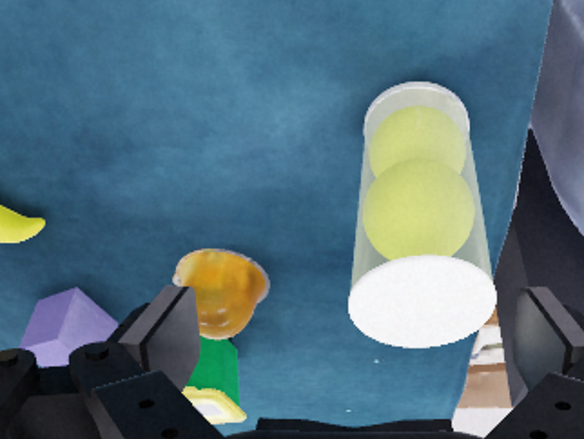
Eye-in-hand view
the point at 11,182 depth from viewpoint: 0.471 meters
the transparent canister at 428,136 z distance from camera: 0.315 meters
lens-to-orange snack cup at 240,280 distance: 0.500 meters
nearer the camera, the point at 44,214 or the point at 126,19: the point at 126,19
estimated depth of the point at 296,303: 0.550 meters
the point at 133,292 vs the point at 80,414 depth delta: 0.464 meters
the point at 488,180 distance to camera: 0.417 meters
